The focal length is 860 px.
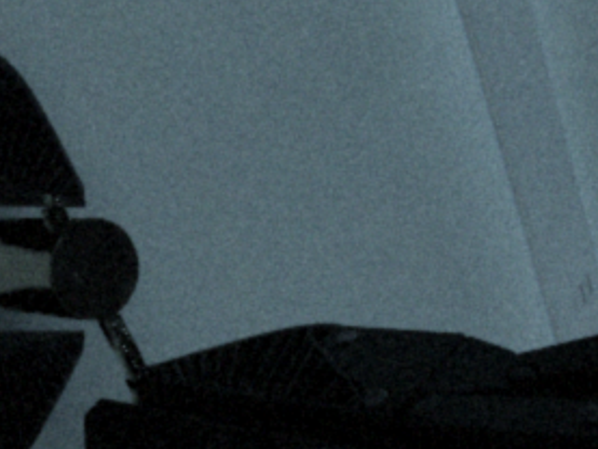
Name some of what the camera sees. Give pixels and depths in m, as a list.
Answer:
- thick silver metal pin (46, 268): 0.161 m
- long silver cotter pin (117, 329): 0.174 m

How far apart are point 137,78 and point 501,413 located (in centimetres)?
16.8

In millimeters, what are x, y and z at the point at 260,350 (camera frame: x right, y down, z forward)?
(-7, 25, 171)

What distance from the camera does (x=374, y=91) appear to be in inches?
13.00

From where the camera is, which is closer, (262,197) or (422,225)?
(262,197)

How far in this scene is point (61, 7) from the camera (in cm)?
23.7

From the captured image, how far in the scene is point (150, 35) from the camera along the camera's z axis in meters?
0.257

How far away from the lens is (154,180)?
25.7cm

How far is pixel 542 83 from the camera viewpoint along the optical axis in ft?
1.370

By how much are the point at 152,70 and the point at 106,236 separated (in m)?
0.101

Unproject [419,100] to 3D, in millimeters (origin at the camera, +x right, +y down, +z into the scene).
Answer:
(50, -50, 351)

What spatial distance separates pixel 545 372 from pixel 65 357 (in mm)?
103

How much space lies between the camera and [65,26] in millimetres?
238

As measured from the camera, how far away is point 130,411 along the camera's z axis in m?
0.166

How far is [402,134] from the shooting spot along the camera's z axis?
0.342 metres

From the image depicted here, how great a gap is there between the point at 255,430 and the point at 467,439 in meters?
0.037
